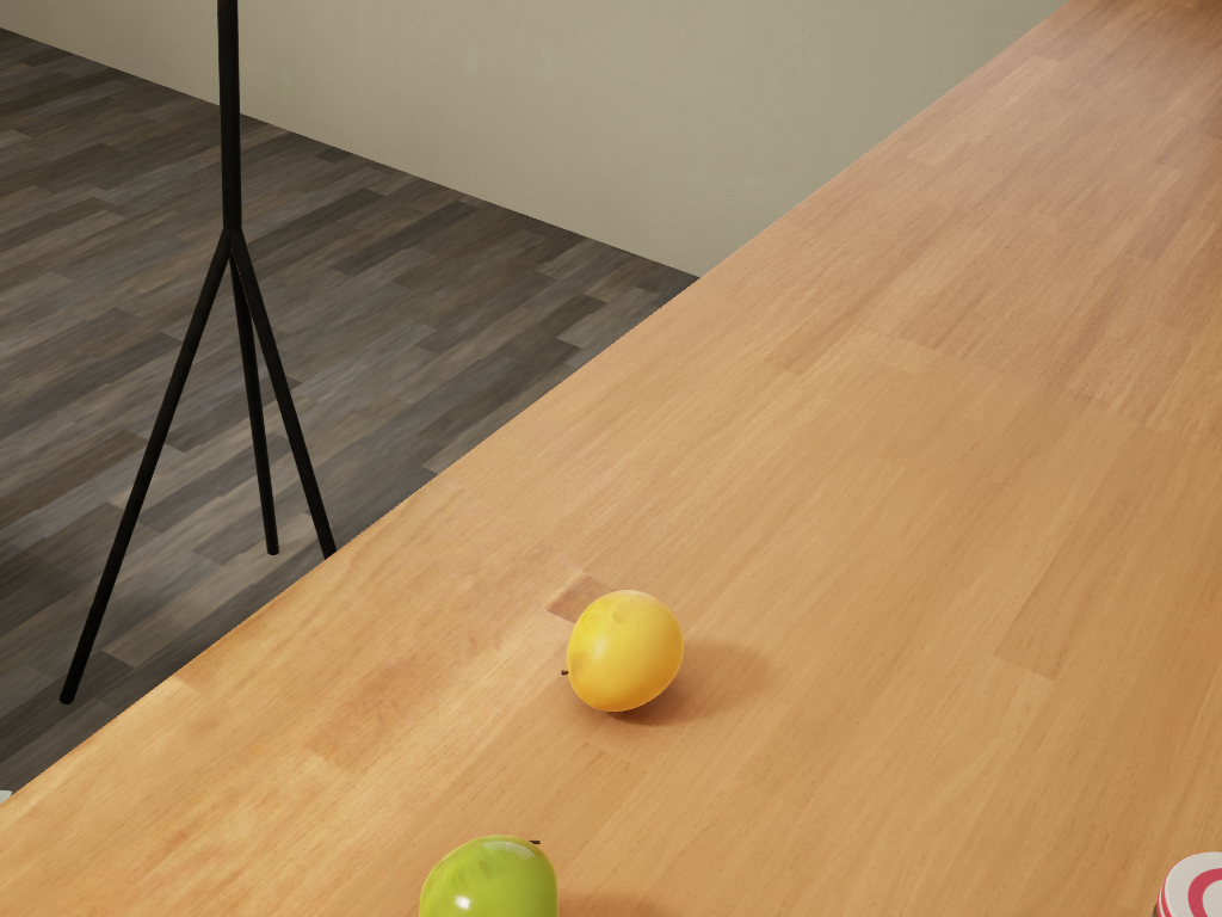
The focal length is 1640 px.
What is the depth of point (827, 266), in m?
1.701
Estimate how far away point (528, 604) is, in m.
1.185
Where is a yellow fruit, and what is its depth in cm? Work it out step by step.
Pixel: (633, 626)
Edge pixels: (578, 696), (666, 607)
Size in pixels = √((666 - 578)² + (696 - 607)²) = 125 px
True size ≈ 8.2 cm
Depth = focal length · true size / size in pixels = 1640 · 8.2 / 125 = 107.6 cm
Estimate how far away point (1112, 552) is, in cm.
132.0
